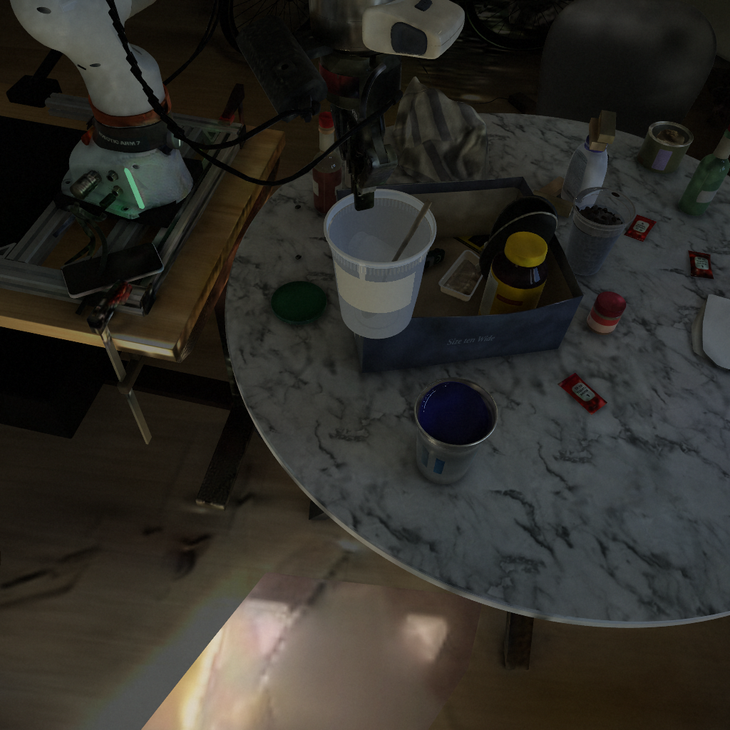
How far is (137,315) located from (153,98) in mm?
539

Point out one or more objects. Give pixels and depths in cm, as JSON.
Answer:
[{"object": "striped cloth", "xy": [454, 146], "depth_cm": 114.3}, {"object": "clear plastic cup", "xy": [591, 244], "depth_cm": 98.0}, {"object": "small jar", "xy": [604, 321], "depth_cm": 93.9}, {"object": "red sachet", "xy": [582, 393], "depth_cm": 89.0}]

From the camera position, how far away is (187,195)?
1.126m

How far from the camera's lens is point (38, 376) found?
1.409 metres

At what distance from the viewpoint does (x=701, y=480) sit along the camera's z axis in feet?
2.681

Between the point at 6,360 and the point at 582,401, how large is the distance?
4.115ft

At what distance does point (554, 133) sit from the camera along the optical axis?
1300mm

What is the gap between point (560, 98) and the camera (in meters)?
1.804

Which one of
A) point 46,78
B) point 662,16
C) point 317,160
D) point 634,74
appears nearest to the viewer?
point 317,160

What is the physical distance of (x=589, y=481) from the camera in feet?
2.661

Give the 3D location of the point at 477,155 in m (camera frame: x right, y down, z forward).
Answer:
(0.205, -0.382, 1.140)

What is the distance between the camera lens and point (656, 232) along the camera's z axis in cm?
111.9

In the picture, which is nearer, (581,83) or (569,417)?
(569,417)

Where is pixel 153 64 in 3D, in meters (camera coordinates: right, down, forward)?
(-0.316, -0.450, 0.937)

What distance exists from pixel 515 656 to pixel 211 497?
75.5cm

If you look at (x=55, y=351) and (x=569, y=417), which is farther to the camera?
(x=55, y=351)

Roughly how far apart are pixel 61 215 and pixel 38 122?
33.2 cm

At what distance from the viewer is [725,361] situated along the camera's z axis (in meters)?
0.932
